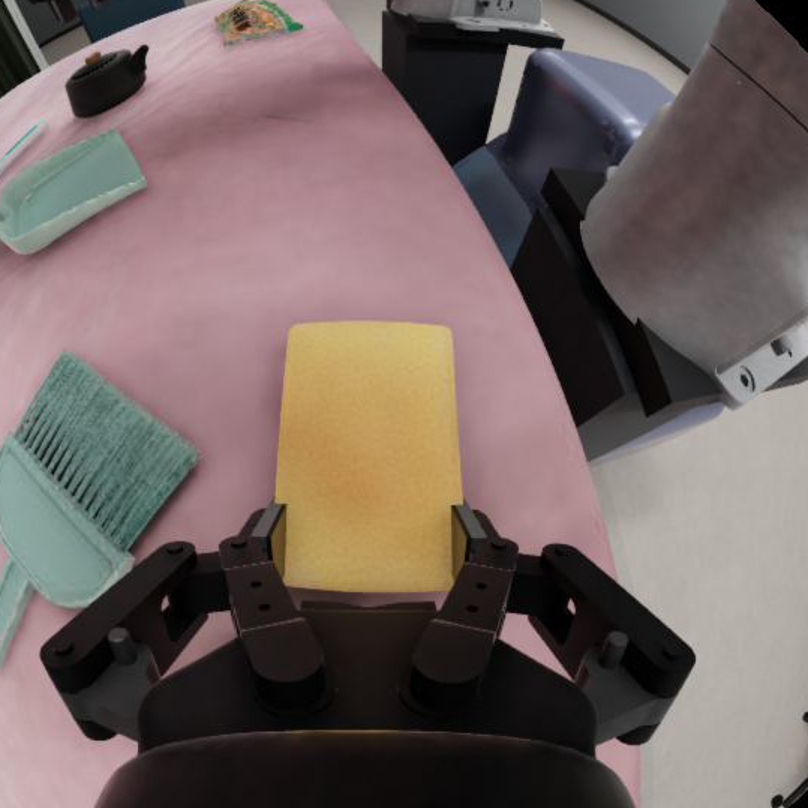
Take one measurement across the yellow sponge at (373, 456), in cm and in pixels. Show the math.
Actual size ≈ 6.8 cm
Edges: (277, 456), (460, 456)
Apparent size = 460 - 277 = 183 px
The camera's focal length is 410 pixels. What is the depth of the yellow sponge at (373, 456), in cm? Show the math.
Distance from the camera = focal length × actual size / apparent size = 410 × 6.8 / 183 = 15.2 cm
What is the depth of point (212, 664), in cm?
6.7
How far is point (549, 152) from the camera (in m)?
0.341
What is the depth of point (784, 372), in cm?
16.4
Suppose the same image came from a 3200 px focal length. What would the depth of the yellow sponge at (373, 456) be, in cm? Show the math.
Distance from the camera = focal length × actual size / apparent size = 3200 × 6.8 / 183 = 118.9 cm
